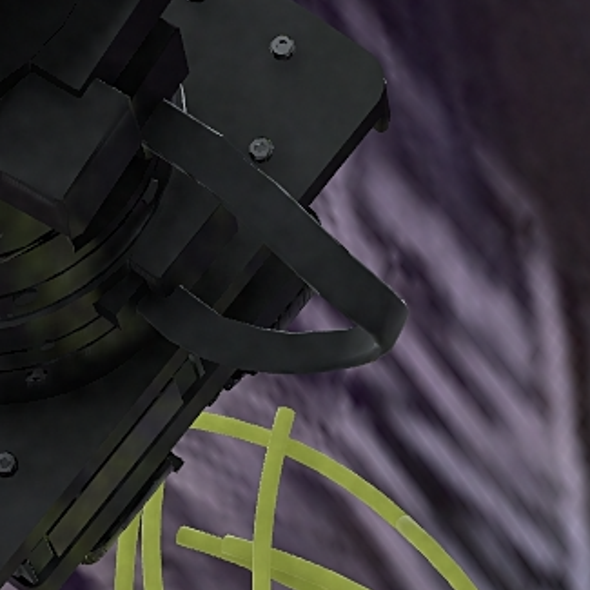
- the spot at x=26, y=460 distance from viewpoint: 0.546 metres
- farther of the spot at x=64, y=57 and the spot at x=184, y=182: the spot at x=184, y=182
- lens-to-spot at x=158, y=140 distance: 0.481 metres
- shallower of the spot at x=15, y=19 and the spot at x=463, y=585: the spot at x=15, y=19
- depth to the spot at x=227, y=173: 0.476 metres
